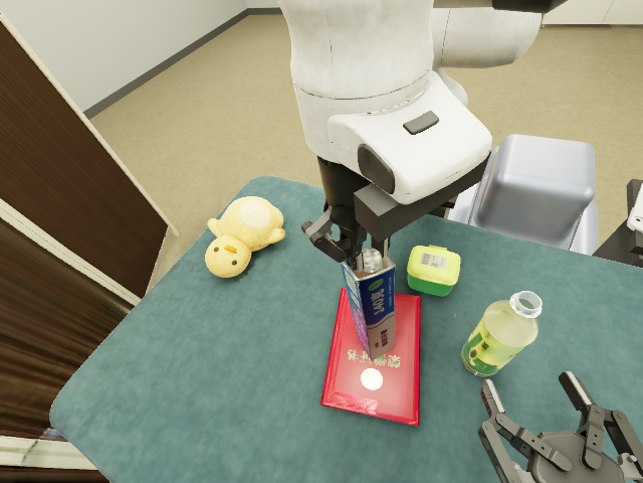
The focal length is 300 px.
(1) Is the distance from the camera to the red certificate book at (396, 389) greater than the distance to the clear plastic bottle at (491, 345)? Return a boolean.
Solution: True
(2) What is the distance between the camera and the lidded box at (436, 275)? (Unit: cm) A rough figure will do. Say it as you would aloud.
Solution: Fifty-four centimetres.
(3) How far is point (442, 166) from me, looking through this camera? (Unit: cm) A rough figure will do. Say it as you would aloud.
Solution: Sixteen centimetres.
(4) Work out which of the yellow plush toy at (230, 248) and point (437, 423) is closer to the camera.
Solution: Point (437, 423).
